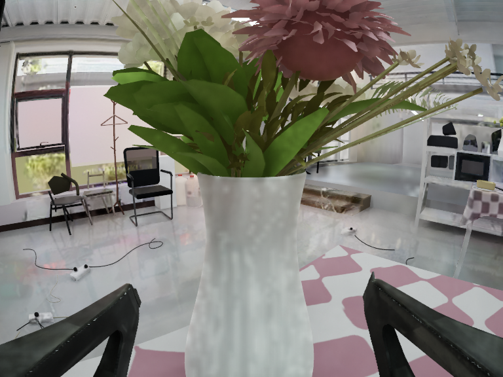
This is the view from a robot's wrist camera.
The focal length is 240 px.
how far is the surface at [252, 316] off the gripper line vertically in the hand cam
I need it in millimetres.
Down: 33 mm.
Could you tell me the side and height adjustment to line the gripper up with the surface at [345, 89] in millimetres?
Right: 62 mm, up: 77 mm.
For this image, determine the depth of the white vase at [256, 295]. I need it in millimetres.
115 mm.
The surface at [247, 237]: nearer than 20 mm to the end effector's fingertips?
No.
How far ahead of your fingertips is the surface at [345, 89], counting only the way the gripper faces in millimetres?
95 mm.
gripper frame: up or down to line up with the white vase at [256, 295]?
Down.
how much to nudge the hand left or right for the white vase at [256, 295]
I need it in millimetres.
Right: 2 mm.
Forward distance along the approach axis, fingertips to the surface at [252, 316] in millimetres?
17 mm.
